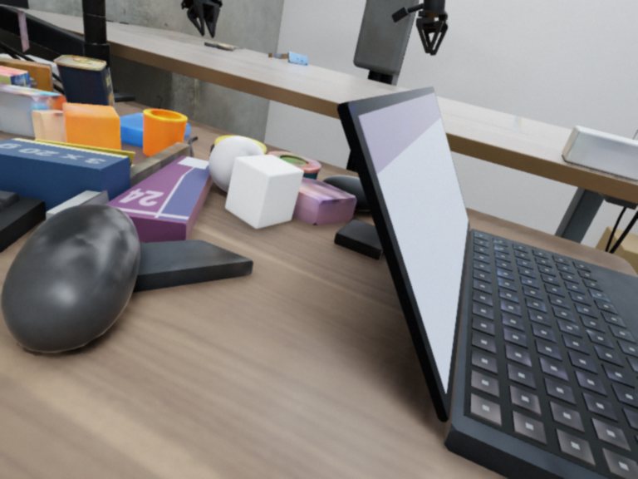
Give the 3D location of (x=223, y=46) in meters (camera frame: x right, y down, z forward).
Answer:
(-0.273, -0.551, 1.161)

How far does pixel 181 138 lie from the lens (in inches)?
20.83

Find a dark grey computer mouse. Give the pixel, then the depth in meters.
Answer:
(93,242), 0.238 meters

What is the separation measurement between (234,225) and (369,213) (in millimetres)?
182

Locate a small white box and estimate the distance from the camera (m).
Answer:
(262, 183), 0.389 m

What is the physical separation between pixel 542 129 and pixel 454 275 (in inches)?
32.92

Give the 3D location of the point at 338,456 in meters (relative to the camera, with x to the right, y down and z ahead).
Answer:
(0.010, 0.108, 0.201)

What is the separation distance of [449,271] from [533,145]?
0.493 metres

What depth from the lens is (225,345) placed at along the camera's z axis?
0.253 meters

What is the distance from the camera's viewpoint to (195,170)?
456 mm

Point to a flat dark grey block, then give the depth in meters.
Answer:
(154, 260), 0.295 meters

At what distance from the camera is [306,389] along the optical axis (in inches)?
9.25

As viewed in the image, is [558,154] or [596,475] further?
[558,154]

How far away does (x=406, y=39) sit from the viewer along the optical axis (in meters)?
1.460

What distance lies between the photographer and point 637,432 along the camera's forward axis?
0.769 ft

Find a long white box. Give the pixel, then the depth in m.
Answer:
(612, 155), 0.537 m

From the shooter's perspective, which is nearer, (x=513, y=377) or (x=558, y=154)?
(x=513, y=377)

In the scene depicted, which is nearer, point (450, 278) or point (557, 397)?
point (557, 397)

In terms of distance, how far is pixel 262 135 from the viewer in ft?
8.026

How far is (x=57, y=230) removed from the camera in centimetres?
24.1

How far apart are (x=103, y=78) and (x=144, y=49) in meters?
0.225
